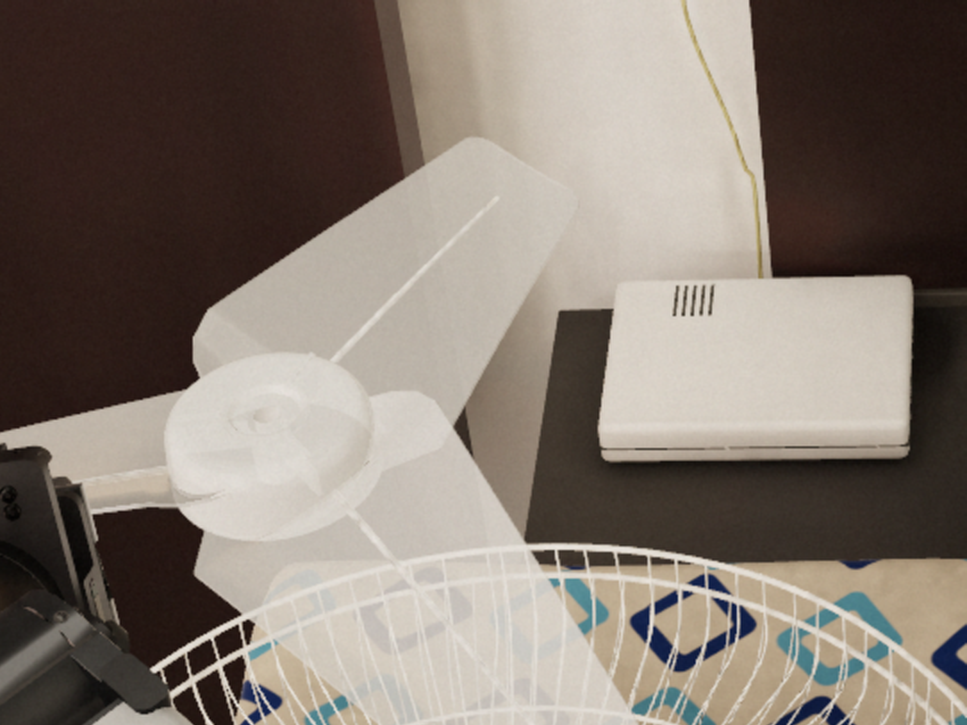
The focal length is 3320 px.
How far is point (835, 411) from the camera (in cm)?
179.5
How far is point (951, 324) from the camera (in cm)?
188.2
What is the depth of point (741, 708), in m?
1.547
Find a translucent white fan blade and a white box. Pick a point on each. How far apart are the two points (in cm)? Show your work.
Translucent white fan blade: at (409, 297), depth ~ 124.8 cm
White box: at (839, 361), depth ~ 182.4 cm
Offset across the image ~ 23.9 cm
Depth offset = 182.4 - 124.8 = 57.6 cm
Distance = sqrt(offset across the image**2 + depth offset**2) = sqrt(23.9**2 + 57.6**2) = 62.4 cm
